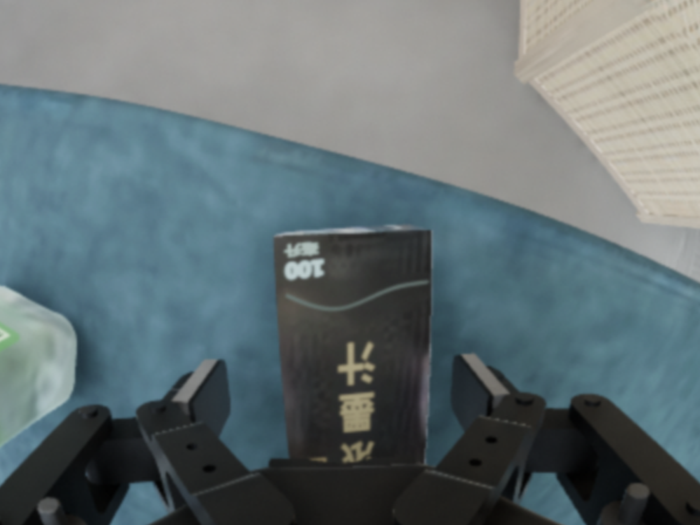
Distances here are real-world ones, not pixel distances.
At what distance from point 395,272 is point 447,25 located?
91.8cm

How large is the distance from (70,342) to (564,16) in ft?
2.742

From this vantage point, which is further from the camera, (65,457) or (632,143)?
(632,143)

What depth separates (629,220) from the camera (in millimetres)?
918

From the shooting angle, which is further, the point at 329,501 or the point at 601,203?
the point at 601,203

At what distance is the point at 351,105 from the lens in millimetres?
867

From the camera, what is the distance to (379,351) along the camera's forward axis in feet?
0.432

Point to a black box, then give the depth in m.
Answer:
[365, 409], 0.134 m

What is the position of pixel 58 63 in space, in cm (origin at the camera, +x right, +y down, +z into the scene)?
(-73.7, -50.0, 82.4)

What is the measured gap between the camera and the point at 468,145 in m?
0.885

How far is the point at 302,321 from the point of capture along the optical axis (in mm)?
130

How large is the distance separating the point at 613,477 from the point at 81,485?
0.381 ft

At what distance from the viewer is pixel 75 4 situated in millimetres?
802

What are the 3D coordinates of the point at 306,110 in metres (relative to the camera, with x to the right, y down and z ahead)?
(-0.093, -0.322, 0.866)

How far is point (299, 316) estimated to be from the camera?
5.10 inches

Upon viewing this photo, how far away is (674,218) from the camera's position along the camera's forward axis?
0.770 meters

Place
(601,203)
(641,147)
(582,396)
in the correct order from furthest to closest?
(601,203) → (641,147) → (582,396)

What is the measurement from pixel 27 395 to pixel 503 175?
3.058ft
